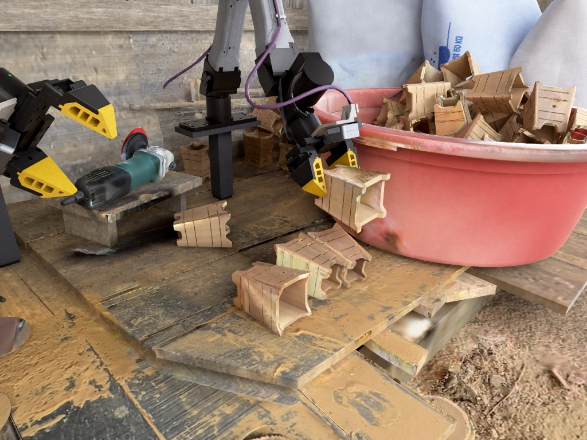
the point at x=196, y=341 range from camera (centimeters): 62.0
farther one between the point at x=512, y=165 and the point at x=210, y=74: point at x=210, y=74
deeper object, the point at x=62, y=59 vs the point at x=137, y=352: point at x=62, y=59
